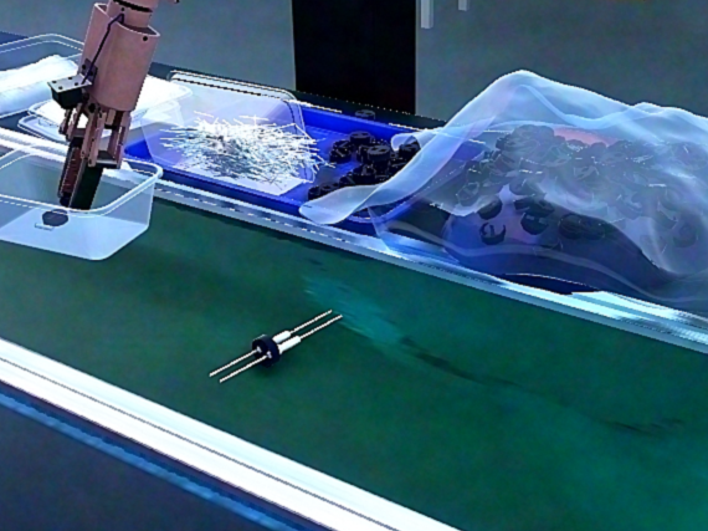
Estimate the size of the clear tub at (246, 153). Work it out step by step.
Real size ≈ 18.1 cm
Edges: (148, 109), (309, 149)
Apparent size = sqrt((309 - 148)^2 + (149 - 109)^2) = 166 px
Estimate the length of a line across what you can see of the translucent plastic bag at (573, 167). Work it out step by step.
Real size ≈ 19.2 cm
Edges: (544, 289), (592, 92)
Apparent size = sqrt((592 - 544)^2 + (289 - 92)^2) = 203 px
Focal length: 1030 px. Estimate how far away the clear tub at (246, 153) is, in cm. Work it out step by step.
Depth = focal length * real size / apparent size = 1030 * 18.1 / 166 = 112.3 cm
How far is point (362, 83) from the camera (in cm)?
146.8
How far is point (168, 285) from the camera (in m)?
0.982
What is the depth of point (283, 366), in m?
0.857
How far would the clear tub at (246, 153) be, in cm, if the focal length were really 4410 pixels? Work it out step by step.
Depth = focal length * real size / apparent size = 4410 * 18.1 / 166 = 480.8 cm
